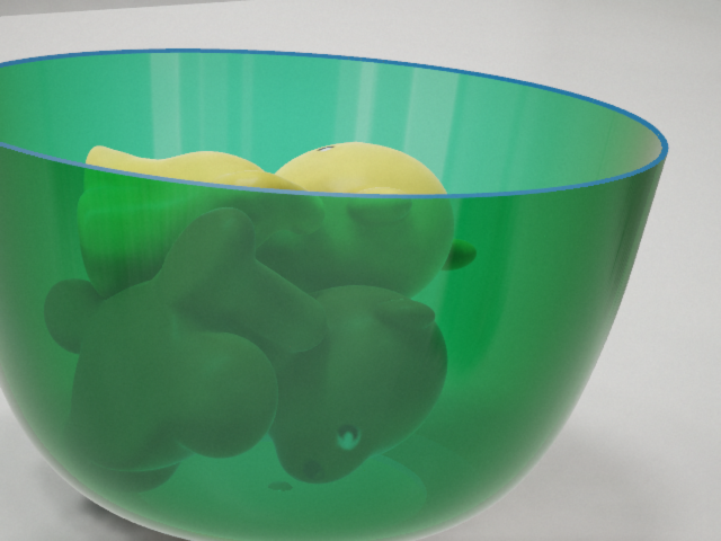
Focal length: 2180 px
viewer distance to the spot at pixel (276, 10): 118.7 centimetres
distance camera to the spot at pixel (615, 538): 46.4 centimetres
the spot at pixel (668, 487) camera range: 49.6 centimetres
the spot at pixel (602, 26) depth (from camera): 121.2 centimetres
the spot at pixel (501, 33) depth (from camera): 116.2 centimetres
farther object (the spot at pixel (661, 194) | the spot at pixel (384, 32)): the spot at pixel (384, 32)
Distance (the spot at pixel (501, 33), the spot at pixel (668, 487)): 68.8 centimetres
